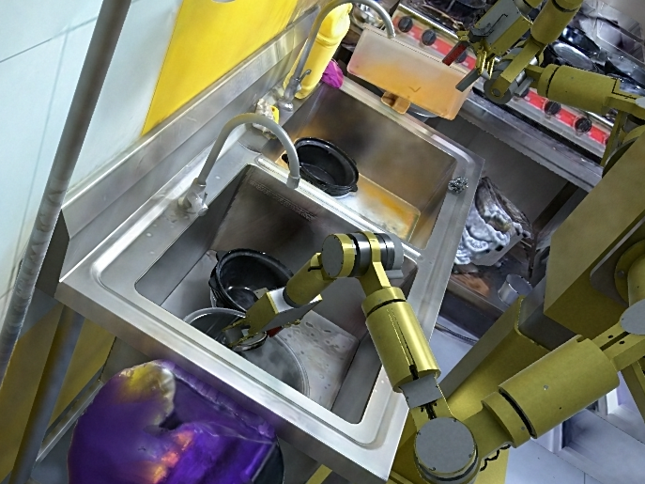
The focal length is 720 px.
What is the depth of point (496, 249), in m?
2.51
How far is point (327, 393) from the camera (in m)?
1.49
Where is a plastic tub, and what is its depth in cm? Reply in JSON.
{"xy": [373, 54], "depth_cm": 183.0}
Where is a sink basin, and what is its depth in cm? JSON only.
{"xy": [332, 111], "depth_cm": 195.5}
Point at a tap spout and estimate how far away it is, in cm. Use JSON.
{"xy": [284, 137], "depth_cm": 112.3}
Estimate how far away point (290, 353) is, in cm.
138.6
